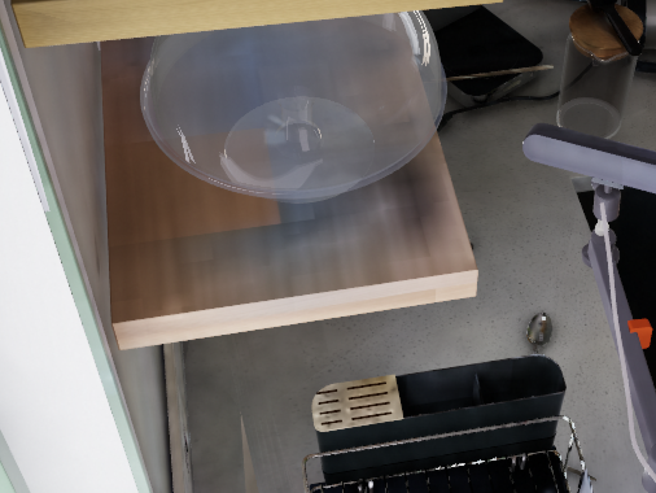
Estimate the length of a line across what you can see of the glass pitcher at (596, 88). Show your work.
Actual size ≈ 10.9 cm
Edges: (561, 79), (628, 96)
Apparent size = √((628 - 561)² + (96 - 79)²) = 69 px
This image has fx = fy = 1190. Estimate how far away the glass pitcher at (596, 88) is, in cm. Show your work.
Depth = focal length × actual size / apparent size = 1190 × 10.9 / 69 = 188.0 cm
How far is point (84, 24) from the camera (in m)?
0.768
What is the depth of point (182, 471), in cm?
139.9
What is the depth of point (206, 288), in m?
1.044
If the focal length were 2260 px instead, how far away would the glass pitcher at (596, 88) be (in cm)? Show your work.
Depth = focal length × actual size / apparent size = 2260 × 10.9 / 69 = 357.0 cm
